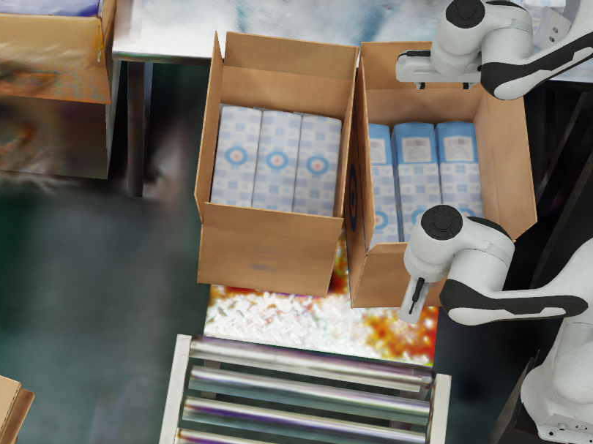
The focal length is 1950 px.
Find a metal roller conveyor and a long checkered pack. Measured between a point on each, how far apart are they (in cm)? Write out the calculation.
Metal roller conveyor: at (378, 374), depth ≈ 422.4 cm
Long checkered pack: at (315, 171), depth ≈ 419.4 cm
Gap in the image plane ≈ 46.2 cm
Depth gap = 422.4 − 419.4 = 3.0 cm
Distance = √(gap in the image plane² + depth gap²) = √(46.2² + 3.0²) = 46.3 cm
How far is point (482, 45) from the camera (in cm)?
361.1
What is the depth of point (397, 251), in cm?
393.9
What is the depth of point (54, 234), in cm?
481.2
